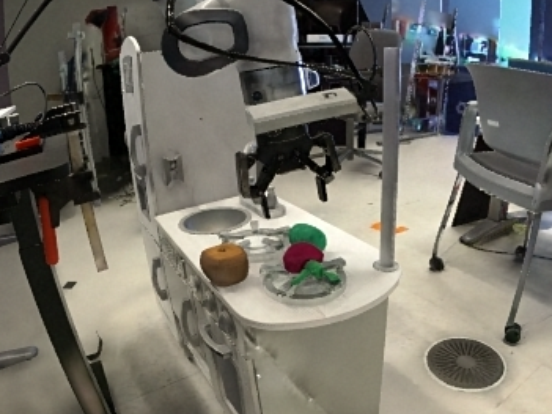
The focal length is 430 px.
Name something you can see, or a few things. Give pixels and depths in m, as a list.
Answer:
- toy oven door (233, 370): 0.747 m
- guest chair (541, 169): 0.991 m
- toy kitchen (181, 288): 0.928 m
- orange brown block (220, 266): 0.651 m

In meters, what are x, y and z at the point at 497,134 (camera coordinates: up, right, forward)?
(0.244, 0.672, 1.195)

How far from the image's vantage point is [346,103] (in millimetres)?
514

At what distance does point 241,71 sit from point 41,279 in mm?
496

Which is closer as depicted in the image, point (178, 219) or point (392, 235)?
point (392, 235)

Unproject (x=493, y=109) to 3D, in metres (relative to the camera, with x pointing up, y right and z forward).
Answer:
(0.318, 0.645, 1.174)

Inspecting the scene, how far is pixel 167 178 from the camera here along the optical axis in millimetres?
986

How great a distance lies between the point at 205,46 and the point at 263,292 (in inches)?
14.53

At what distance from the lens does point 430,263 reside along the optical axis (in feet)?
5.254

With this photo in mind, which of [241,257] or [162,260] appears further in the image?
[162,260]

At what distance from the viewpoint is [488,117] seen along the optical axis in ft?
3.991

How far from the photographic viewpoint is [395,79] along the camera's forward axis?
1.959 feet

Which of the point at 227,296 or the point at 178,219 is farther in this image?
the point at 178,219

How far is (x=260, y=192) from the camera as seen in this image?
2.013ft

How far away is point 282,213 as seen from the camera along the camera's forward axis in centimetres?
94.8

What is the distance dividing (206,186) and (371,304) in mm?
586

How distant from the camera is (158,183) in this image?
997 mm

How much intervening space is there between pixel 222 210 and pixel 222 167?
0.374 ft
